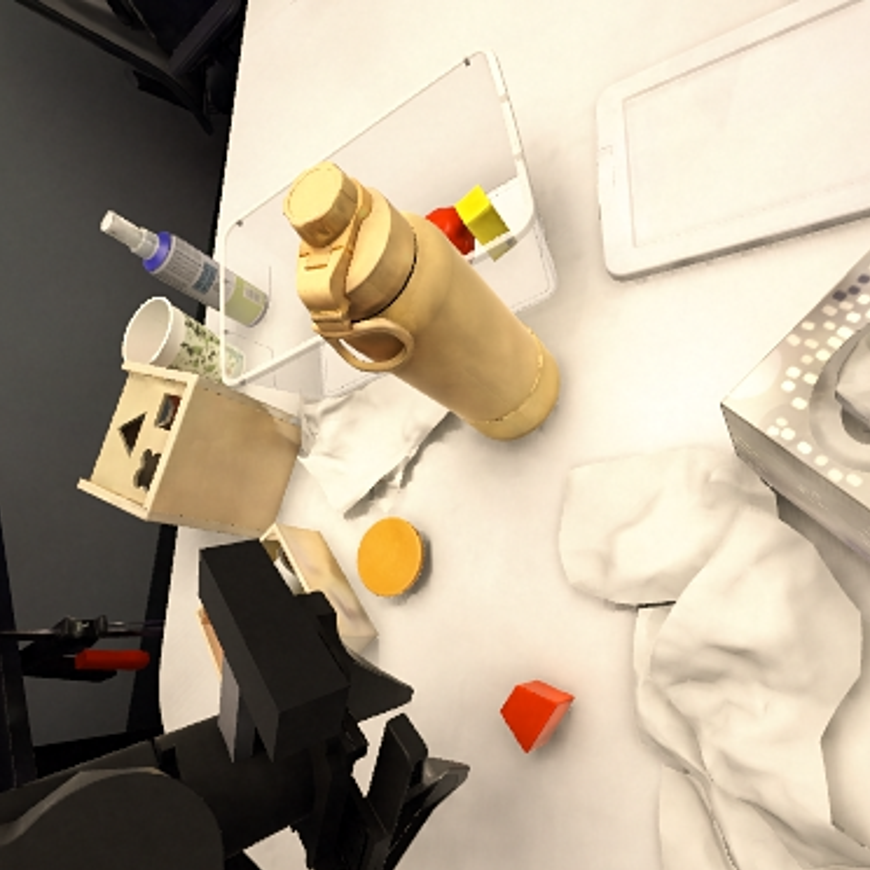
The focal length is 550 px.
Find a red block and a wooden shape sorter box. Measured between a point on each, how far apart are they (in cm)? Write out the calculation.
Red block: pixel (529, 707), depth ≈ 38.4 cm
Wooden shape sorter box: pixel (225, 475), depth ≈ 54.9 cm
Offset in the image plane ≈ 32.3 cm
Depth offset = 54.9 − 38.4 = 16.5 cm
Straight-line distance = √(offset in the image plane² + depth offset²) = √(32.3² + 16.5²) = 36.3 cm
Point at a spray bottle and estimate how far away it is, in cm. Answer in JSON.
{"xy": [181, 267], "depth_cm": 61.0}
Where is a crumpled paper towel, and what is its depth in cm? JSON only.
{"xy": [786, 733], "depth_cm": 31.2}
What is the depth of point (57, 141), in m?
1.566
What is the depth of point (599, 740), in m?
0.395
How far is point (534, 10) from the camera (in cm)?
59.9
